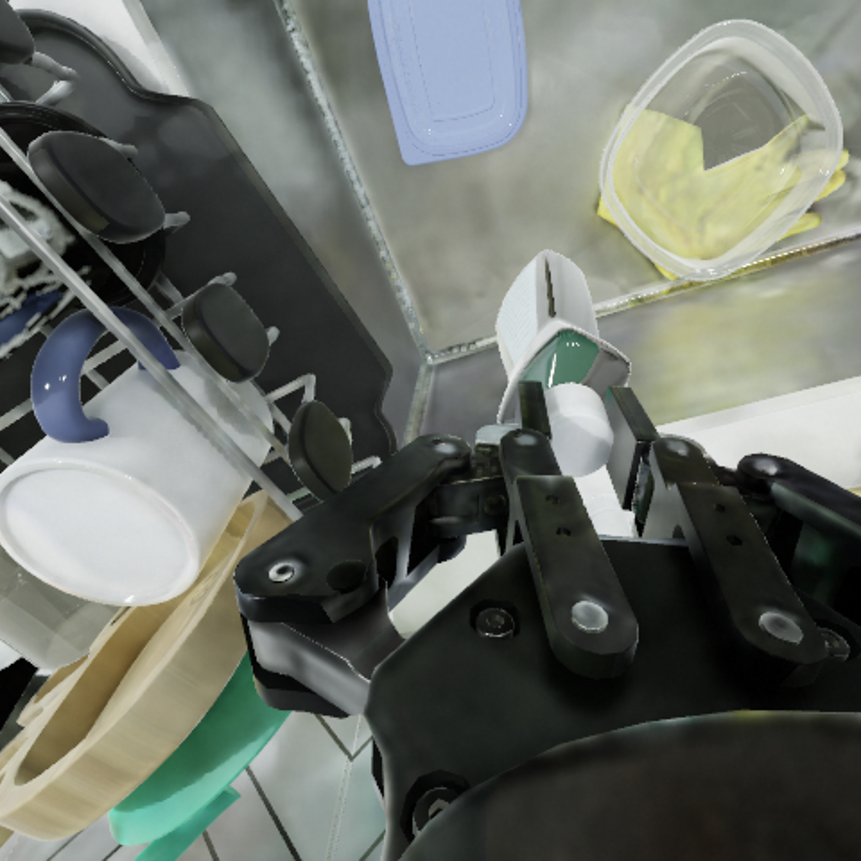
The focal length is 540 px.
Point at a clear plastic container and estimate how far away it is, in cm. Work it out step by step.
Position in the image: (709, 162)
Edge pixels: (647, 79), (792, 224)
Size in the image = √((792 − 647)² + (224 − 79)²) = 205 px
Real size ≈ 17.0 cm
Depth = focal length × real size / size in the image = 540 × 17.0 / 205 = 44.8 cm
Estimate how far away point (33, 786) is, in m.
0.18
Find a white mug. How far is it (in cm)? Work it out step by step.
Position in the image: (144, 537)
Edge pixels: (35, 417), (193, 581)
Size in the image = √((193 − 35)² + (581 − 417)²) = 228 px
Real size ≈ 8.6 cm
Depth = focal length × real size / size in the image = 540 × 8.6 / 228 = 20.4 cm
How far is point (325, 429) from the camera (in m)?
0.25
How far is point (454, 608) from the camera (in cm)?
8.3
